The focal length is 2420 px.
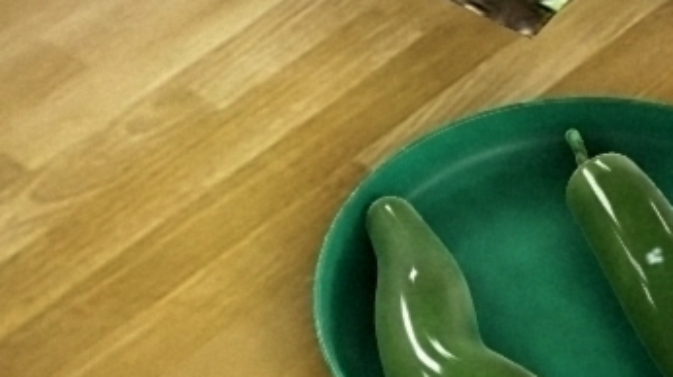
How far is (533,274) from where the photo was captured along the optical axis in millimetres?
812

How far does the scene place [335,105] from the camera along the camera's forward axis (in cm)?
88.1

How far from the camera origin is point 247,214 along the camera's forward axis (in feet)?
2.764

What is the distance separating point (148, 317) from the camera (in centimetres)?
81.0

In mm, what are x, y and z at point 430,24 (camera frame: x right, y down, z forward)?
(35, -62, 911)

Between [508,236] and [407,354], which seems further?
[508,236]

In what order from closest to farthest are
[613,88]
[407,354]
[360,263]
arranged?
1. [407,354]
2. [360,263]
3. [613,88]

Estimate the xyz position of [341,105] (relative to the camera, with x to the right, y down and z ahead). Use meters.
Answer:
(0.002, -0.030, 0.881)

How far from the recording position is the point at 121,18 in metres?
0.921

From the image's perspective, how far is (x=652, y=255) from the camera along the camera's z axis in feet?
2.551

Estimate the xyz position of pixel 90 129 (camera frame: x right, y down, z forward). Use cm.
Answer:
(-8.9, -2.1, 87.7)

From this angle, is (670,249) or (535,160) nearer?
(670,249)

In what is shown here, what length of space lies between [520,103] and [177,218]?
0.412 feet

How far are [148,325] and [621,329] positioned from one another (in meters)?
0.156

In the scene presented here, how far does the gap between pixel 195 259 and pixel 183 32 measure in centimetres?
12.0

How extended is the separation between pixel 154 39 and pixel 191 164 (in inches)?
2.76

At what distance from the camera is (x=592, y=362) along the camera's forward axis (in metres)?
0.783

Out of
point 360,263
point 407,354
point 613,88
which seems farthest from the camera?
point 613,88

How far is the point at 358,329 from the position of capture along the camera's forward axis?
31.38 inches

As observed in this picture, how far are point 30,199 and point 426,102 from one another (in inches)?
5.80

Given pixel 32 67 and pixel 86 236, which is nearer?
pixel 86 236

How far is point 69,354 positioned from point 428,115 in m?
0.165

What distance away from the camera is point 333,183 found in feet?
2.795
